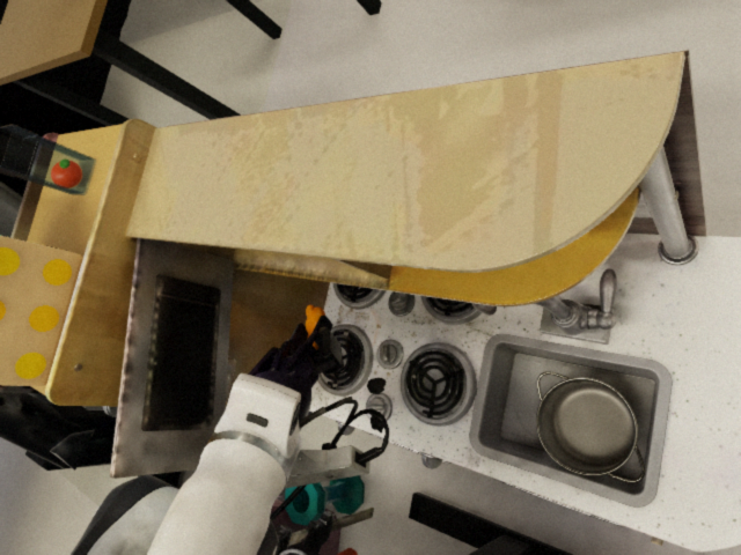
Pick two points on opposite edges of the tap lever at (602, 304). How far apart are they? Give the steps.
Physical span ≈ 7.2 cm
Edge pixels: (602, 274), (602, 329)
Span in pixels = 329 - 274 = 55 px
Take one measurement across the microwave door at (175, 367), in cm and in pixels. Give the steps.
Physical span ≈ 30.8 cm
Edge pixels: (163, 472), (190, 247)
Span in pixels = sqrt((190 - 163)^2 + (472 - 247)^2) = 227 px
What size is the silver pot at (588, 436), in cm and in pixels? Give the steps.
Physical span ≈ 13.0 cm
Edge pixels: (583, 475), (598, 379)
Span in pixels = sqrt((598 - 583)^2 + (475 - 379)^2) = 97 px
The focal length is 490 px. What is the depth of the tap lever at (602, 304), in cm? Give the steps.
Depth = focal length * physical span / span in pixels = 490 * 7.2 / 55 = 64.1 cm
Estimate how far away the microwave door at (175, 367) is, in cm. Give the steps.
Depth = focal length * physical span / span in pixels = 490 * 30.8 / 227 = 66.5 cm
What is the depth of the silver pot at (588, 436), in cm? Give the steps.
Depth = focal length * physical span / span in pixels = 490 * 13.0 / 97 = 65.7 cm
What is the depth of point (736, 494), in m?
0.570
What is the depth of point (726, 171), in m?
1.135
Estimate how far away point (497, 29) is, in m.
1.582
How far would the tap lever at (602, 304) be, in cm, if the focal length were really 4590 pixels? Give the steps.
Depth = focal length * physical span / span in pixels = 4590 * 7.2 / 55 = 600.9 cm
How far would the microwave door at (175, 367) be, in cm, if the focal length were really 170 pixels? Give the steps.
Depth = focal length * physical span / span in pixels = 170 * 30.8 / 227 = 23.1 cm
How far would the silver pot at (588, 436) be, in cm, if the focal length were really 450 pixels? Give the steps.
Depth = focal length * physical span / span in pixels = 450 * 13.0 / 97 = 60.3 cm
